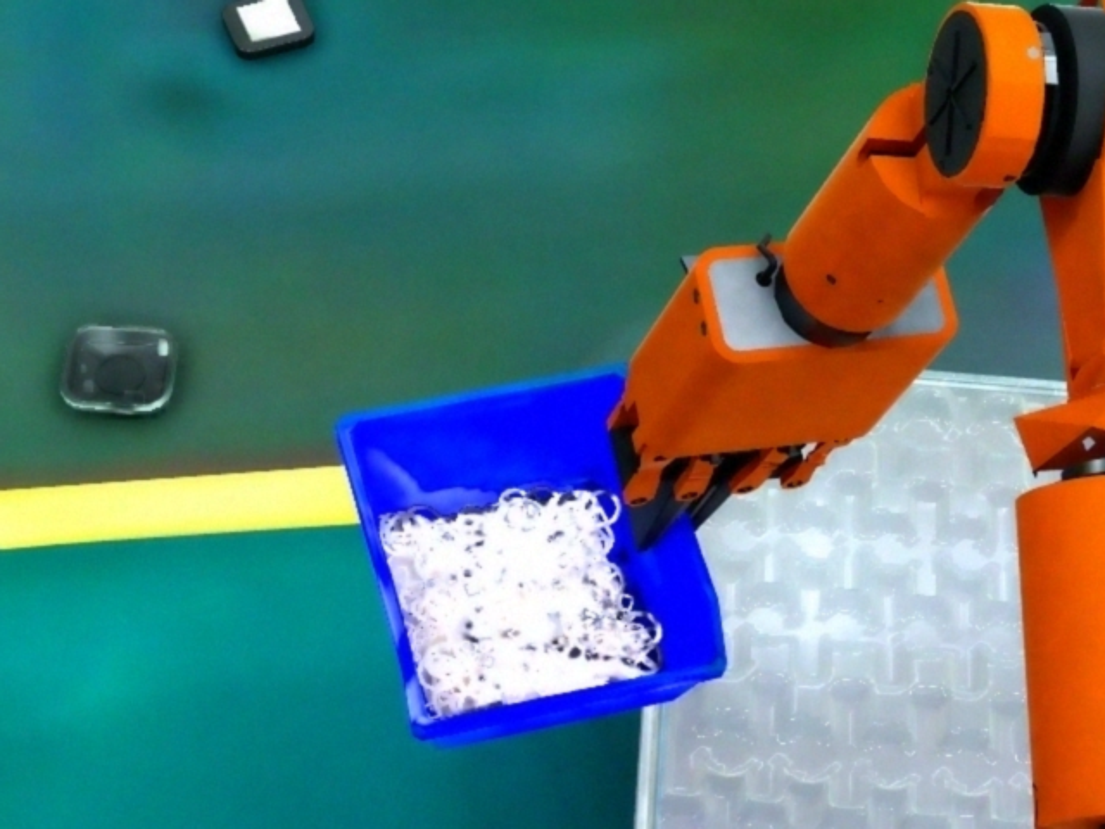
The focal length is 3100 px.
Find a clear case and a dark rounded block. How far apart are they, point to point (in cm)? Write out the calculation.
Clear case: pixel (135, 368), depth ≈ 142.6 cm
Dark rounded block: pixel (284, 25), depth ≈ 155.5 cm
Offset across the image ≈ 18.2 cm
Depth offset = 155.5 − 142.6 = 12.9 cm
Total distance = √(offset across the image² + depth offset²) = √(18.2² + 12.9²) = 22.3 cm
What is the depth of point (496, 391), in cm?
116.1
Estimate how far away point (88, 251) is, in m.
1.472
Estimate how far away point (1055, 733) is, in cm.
81.7
